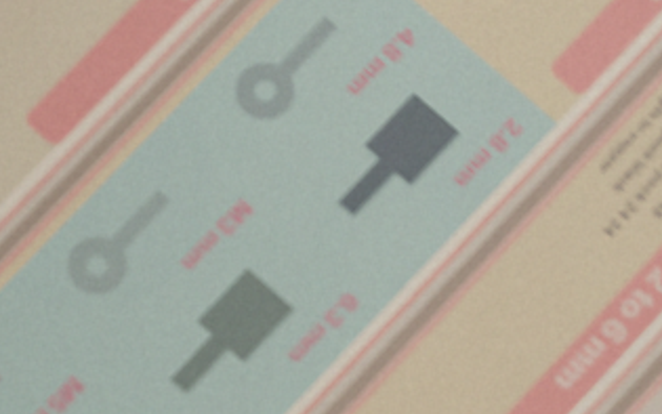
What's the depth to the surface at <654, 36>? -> 1.24 m
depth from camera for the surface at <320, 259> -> 1.22 m
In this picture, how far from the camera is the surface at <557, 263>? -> 1.21 m
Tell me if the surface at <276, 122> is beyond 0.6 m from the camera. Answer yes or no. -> yes
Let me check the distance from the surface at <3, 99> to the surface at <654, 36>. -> 0.15 m
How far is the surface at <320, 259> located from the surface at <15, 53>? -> 0.09 m
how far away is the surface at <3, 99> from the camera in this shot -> 1.23 m
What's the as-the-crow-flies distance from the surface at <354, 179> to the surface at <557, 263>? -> 0.05 m
